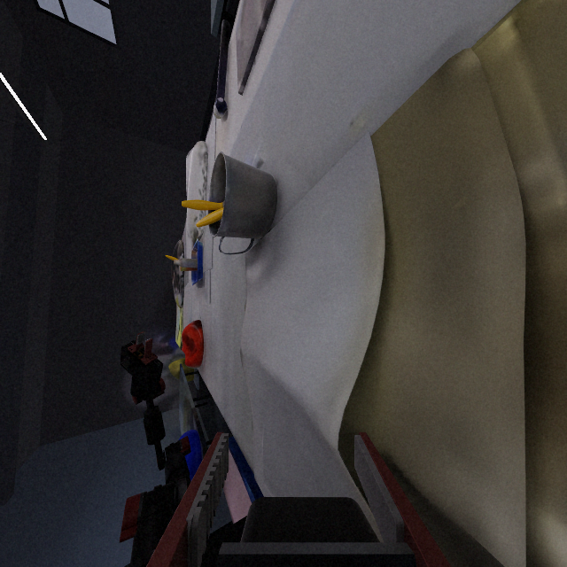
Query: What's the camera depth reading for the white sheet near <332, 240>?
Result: 221 mm
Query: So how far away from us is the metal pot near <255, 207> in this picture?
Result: 325 mm
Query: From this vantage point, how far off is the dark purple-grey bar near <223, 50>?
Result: 626 mm
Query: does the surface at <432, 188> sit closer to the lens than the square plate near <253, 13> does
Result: yep
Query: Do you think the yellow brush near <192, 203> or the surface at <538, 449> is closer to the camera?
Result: the surface at <538, 449>
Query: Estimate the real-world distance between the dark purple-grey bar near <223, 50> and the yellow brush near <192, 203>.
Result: 630 mm
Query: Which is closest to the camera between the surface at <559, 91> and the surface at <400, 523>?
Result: the surface at <400, 523>
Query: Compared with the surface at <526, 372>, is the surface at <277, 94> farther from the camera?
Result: yep
